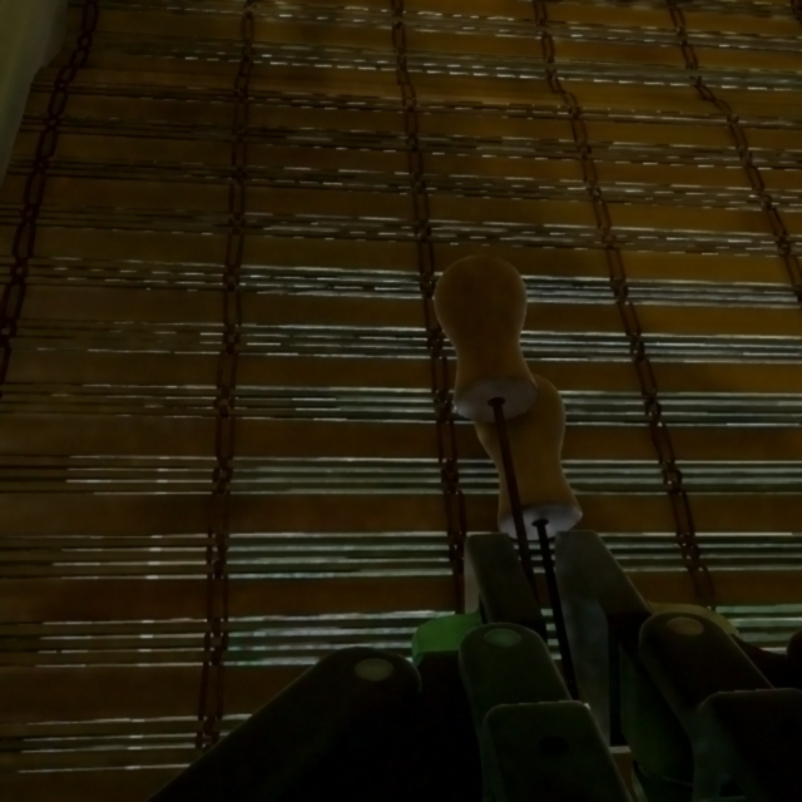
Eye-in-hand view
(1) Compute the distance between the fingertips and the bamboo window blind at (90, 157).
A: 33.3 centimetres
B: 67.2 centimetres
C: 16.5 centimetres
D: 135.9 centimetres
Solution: C
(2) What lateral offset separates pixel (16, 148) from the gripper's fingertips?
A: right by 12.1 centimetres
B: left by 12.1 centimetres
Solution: B
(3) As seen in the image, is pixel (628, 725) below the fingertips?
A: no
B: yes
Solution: B
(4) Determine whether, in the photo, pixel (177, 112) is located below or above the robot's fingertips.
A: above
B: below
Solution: A
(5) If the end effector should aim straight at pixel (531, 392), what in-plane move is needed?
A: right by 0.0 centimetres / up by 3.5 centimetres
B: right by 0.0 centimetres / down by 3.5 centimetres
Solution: A
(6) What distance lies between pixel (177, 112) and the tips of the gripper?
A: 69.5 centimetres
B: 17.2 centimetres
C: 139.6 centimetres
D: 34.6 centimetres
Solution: B
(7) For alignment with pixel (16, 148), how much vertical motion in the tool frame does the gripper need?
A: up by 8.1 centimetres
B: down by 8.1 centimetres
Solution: A
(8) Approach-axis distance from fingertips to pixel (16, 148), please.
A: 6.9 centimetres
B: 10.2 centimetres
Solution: B
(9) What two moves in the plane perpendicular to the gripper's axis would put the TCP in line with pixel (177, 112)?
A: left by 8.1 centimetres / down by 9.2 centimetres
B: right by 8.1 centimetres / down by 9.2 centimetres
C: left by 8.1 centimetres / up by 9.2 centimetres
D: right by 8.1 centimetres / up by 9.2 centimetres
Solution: C
